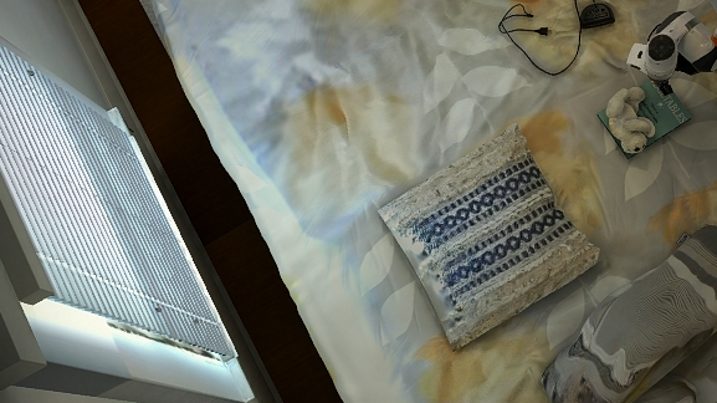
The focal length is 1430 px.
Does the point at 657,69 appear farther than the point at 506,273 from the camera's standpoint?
No

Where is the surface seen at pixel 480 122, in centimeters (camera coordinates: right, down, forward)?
(36.5, -23.6, 428.4)

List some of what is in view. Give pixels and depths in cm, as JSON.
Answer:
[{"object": "black electronic gadget", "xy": [599, 9], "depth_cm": 423.3}, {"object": "white plush bear", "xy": [624, 127], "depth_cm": 408.1}, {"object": "grey patterned cushion", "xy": [685, 315], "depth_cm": 384.2}]

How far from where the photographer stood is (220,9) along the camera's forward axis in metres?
4.515

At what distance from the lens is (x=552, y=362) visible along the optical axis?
408.0cm

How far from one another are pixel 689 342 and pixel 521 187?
66.1cm

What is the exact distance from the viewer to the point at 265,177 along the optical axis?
4.393 m

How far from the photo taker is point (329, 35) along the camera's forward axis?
4439 millimetres

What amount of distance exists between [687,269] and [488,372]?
0.641 metres

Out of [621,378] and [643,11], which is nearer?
[621,378]

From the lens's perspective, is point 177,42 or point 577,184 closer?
point 577,184

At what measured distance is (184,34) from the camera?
14.885 feet

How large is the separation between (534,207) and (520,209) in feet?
0.145

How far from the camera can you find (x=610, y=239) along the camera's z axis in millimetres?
4129

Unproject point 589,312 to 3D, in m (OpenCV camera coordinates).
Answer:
(0.661, 0.318, 4.095)

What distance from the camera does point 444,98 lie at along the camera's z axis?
4.322 meters

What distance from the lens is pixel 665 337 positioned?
3821 millimetres

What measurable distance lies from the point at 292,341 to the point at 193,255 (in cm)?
46.1
